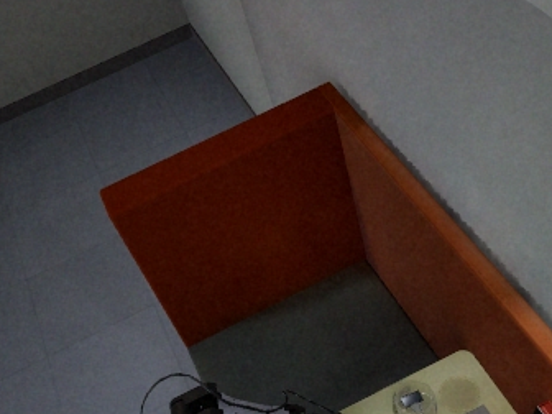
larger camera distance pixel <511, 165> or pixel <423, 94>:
Pixel <423, 94>
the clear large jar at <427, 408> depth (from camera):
6.2 feet
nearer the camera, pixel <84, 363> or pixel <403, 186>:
Pixel <403, 186>
